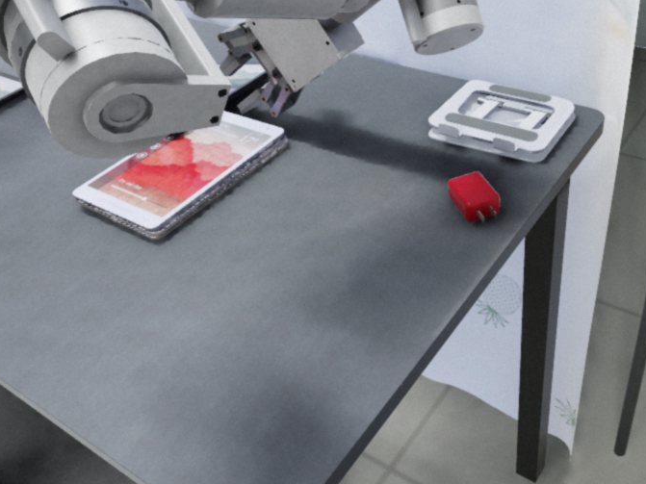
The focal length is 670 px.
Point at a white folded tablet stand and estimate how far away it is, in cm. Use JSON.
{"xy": [502, 119], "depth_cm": 77.2}
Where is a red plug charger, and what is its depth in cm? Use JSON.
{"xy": [466, 188], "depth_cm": 65.0}
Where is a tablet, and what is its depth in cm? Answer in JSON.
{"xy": [172, 164], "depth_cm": 73.6}
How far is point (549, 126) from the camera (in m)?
0.73
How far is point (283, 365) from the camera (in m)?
0.54
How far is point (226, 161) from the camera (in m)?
0.73
